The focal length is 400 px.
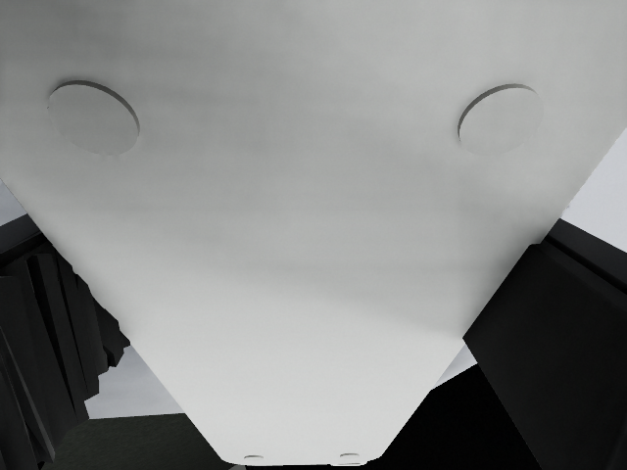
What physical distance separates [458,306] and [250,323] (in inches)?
1.48

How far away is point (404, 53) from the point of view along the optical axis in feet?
0.114

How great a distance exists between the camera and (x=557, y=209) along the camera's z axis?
51mm

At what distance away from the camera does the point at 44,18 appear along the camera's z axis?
0.104 feet

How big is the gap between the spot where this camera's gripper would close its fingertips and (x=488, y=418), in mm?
1711

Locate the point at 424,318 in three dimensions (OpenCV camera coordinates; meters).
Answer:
(0.021, 0.015, 0.073)

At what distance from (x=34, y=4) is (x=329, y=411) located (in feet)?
0.376

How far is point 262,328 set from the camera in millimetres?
75

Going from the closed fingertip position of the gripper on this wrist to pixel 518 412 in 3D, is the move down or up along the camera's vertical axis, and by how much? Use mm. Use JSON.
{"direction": "down", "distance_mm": 21}

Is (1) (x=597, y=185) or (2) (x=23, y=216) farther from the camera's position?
(1) (x=597, y=185)

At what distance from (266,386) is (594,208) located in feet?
0.964

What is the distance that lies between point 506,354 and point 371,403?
0.059m

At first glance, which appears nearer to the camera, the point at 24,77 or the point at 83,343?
the point at 24,77

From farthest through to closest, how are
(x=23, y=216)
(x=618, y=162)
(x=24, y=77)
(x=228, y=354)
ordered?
(x=618, y=162) > (x=228, y=354) > (x=23, y=216) > (x=24, y=77)

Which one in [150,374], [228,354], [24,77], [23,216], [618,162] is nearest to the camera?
[24,77]

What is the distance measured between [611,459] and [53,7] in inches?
2.63

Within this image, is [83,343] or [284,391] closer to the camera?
[83,343]

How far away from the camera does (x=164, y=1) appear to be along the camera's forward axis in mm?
31

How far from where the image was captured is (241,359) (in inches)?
3.39

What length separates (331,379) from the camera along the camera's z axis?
0.097 m

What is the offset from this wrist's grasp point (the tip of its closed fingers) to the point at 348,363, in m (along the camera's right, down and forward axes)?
(0.011, 0.024, 0.007)

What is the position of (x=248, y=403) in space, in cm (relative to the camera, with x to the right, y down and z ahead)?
(-1.8, 4.7, 11.0)

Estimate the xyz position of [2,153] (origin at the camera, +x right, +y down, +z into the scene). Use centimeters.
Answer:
(-3.3, -0.9, 4.2)

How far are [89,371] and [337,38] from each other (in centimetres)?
6.1

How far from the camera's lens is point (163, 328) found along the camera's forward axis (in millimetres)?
74

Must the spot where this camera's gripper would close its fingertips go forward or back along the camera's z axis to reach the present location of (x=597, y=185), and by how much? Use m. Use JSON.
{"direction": "forward", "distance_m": 0.176}

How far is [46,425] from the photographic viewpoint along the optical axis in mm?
53
